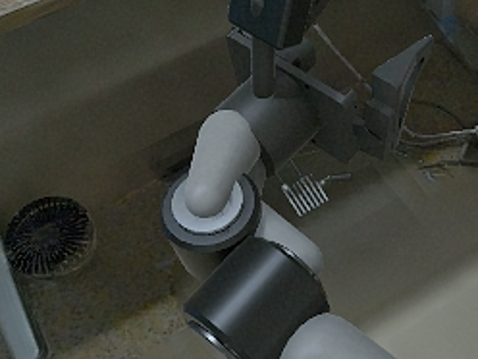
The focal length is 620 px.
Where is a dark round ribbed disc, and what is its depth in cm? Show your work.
Position in the image: (31, 248)
Edges: (4, 239), (96, 239)
Apparent size = 96 − 4 = 92 px
Actual size ≈ 21.2 cm
Distance from the camera = focal length × actual size ÷ apparent size = 620 × 21.2 ÷ 92 = 142.9 cm
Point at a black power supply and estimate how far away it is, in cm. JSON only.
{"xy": [469, 153], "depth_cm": 161.8}
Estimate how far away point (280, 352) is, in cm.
31.9
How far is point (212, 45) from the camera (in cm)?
188.4
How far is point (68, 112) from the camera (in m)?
1.770
